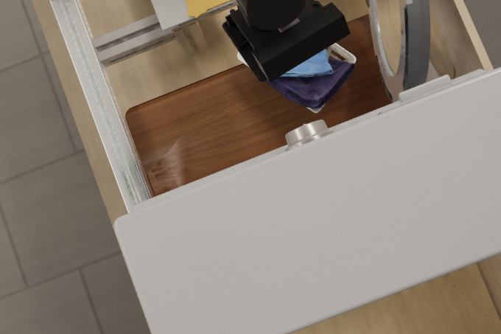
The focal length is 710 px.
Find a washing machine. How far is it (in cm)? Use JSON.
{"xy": [265, 246], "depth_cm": 59.9}
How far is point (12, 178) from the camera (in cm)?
201.9
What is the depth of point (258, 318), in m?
0.59
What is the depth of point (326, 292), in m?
0.59
